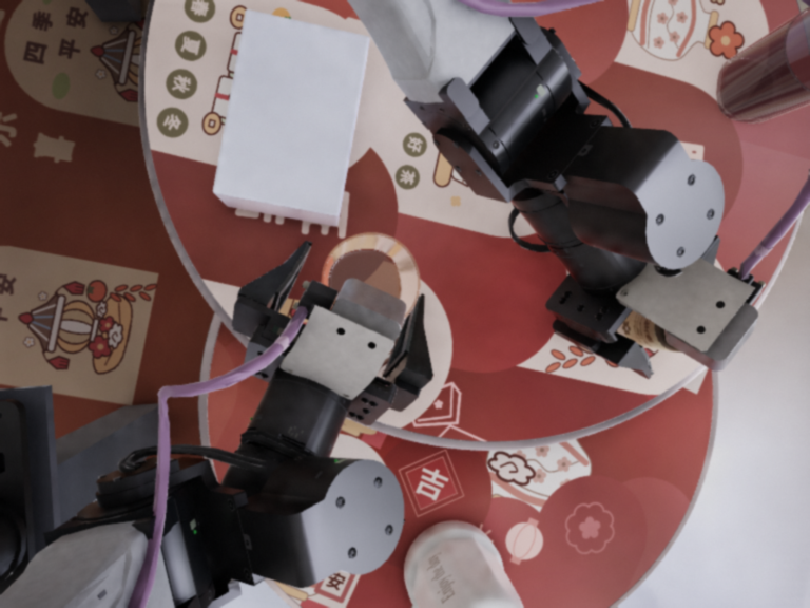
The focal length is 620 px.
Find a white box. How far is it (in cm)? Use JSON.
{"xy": [277, 108], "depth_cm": 44.7}
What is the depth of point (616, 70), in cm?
54.2
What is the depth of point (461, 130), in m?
0.34
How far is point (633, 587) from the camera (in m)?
0.61
